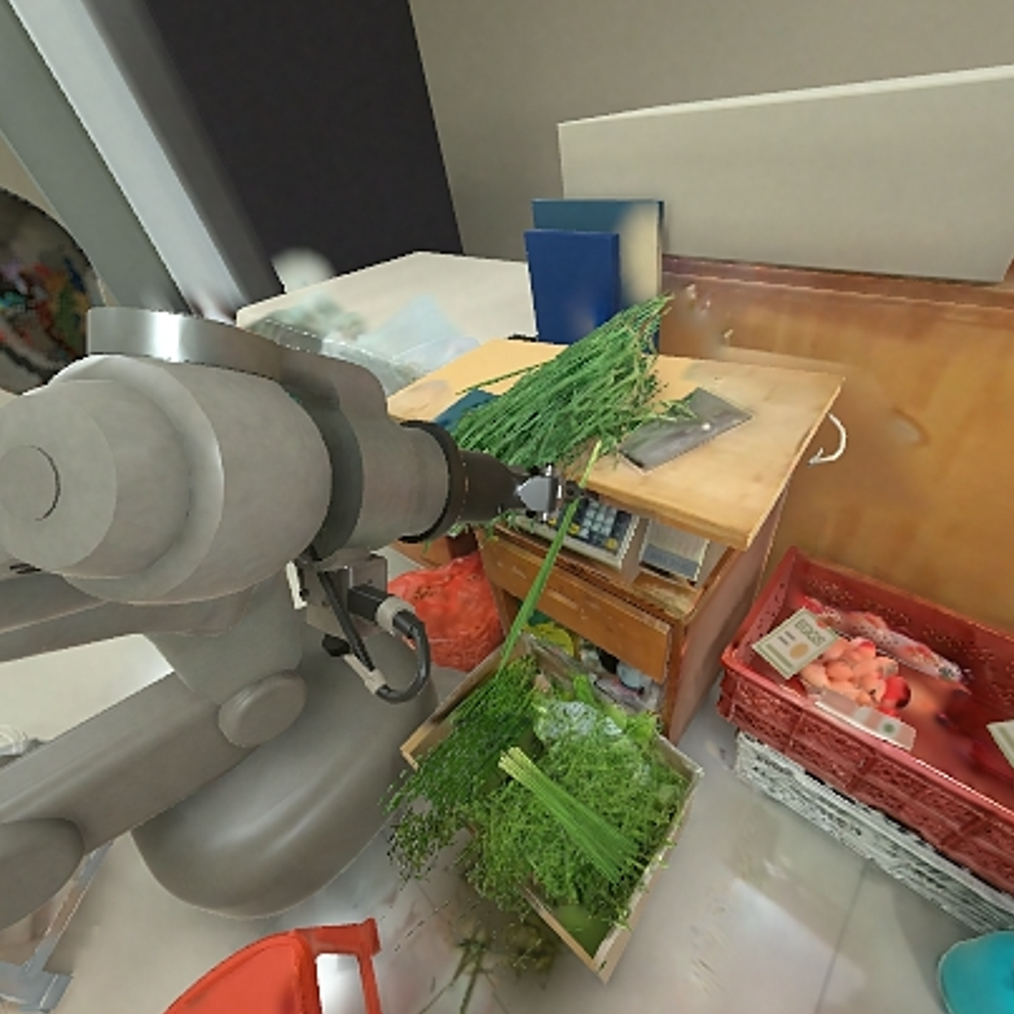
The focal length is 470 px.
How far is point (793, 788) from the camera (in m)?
0.902
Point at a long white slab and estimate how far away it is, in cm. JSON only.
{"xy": [778, 179], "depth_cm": 69.7}
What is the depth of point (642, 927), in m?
0.851
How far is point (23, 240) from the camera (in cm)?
48.2
